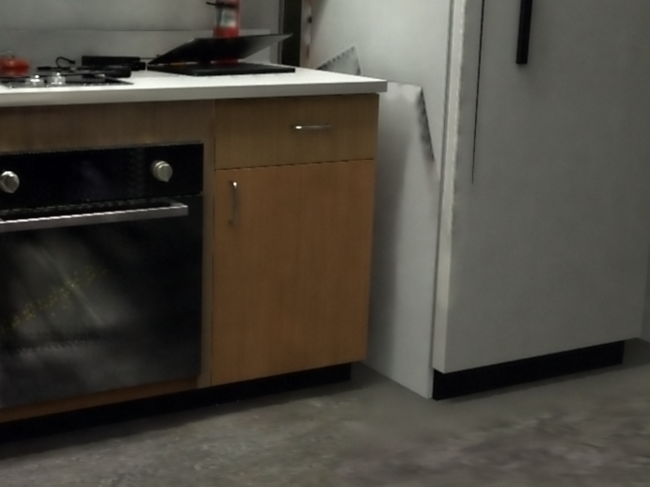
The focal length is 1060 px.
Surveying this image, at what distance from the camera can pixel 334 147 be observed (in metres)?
2.78

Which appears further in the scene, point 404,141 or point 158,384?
point 404,141

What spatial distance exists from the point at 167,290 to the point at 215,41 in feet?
2.30

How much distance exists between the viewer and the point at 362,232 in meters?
2.89

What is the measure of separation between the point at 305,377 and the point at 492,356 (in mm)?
517

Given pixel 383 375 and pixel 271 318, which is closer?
pixel 271 318

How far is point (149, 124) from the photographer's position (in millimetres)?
2483

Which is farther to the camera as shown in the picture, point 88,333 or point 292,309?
point 292,309

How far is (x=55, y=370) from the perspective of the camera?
2.46m

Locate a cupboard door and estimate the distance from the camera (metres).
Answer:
(265,234), 2.728 metres

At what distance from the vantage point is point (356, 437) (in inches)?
106.30

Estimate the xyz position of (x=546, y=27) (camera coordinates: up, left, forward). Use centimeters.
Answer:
(56.4, -57.6, 285.0)

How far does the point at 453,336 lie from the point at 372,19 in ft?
2.99

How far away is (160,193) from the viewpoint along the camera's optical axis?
8.243 ft

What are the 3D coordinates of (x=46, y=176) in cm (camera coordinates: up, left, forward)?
(15.1, 62.5, 234.8)

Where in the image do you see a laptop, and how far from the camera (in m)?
(253,45), 2.973 m

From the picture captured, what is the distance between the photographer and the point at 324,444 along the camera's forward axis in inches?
104.34

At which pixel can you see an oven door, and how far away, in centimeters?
(87,323), 248.2 centimeters

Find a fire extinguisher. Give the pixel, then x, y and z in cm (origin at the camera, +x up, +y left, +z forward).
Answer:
(226, 4), at (69.1, 28.5, 306.0)

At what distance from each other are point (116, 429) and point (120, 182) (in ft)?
2.14

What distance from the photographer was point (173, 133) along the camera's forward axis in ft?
8.28
